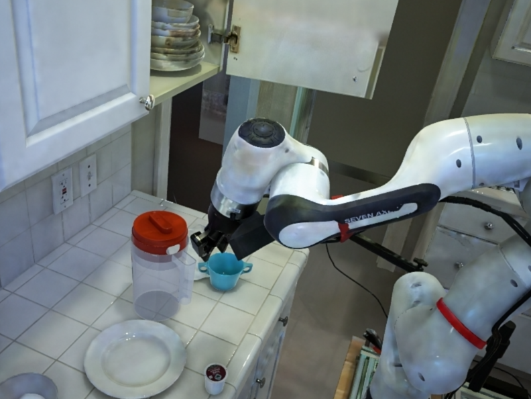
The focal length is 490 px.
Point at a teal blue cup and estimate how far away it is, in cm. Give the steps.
Pixel: (226, 268)
Endpoints: (213, 254), (237, 280)
Apparent size = sqrt((237 - 213)^2 + (280 - 254)^2) = 35 px
Actual size ≈ 9.8 cm
Distance = focal length * actual size / apparent size = 490 * 9.8 / 35 = 137.2 cm
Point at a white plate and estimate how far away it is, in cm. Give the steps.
Pixel: (129, 363)
Endpoints: (83, 359), (185, 359)
Apparent size = 185 - 83 = 102 px
Actual size ≈ 21.0 cm
Distance = focal length * actual size / apparent size = 490 * 21.0 / 102 = 100.9 cm
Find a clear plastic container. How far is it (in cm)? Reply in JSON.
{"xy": [161, 281], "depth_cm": 110.7}
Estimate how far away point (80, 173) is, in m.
1.35
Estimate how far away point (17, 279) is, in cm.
123.3
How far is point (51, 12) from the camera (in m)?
0.68
